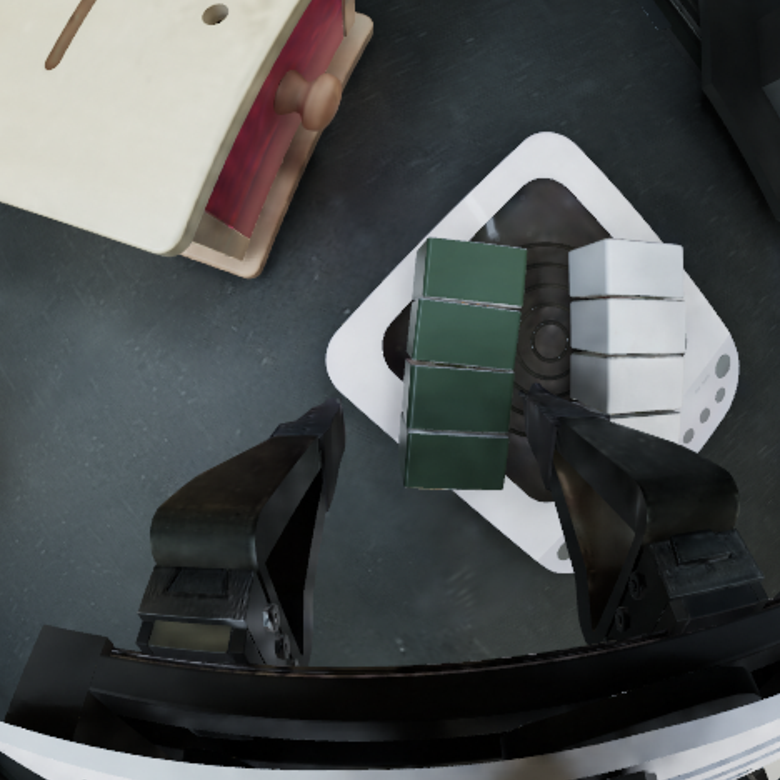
A grasp on the green sushi slice at [460, 337] requires a jaw opening of about 0.021 m.
The real-world length of the green sushi slice at [460, 337] comes to approximately 0.040 m.
The direct distance between the green sushi slice at [460, 337] and the green sushi roll block at [457, 457] works out to 0.042 m.
